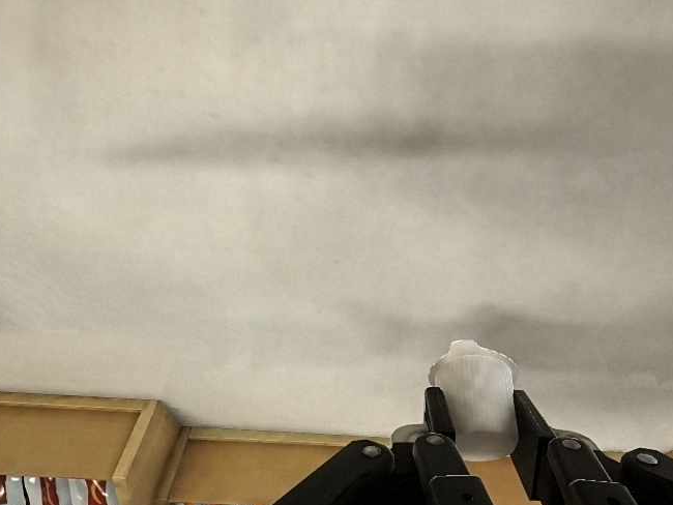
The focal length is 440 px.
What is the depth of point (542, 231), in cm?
16.2
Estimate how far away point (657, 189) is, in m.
0.147
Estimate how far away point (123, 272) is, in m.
0.190
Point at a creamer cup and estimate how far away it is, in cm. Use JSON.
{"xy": [488, 404], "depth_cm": 14.7}
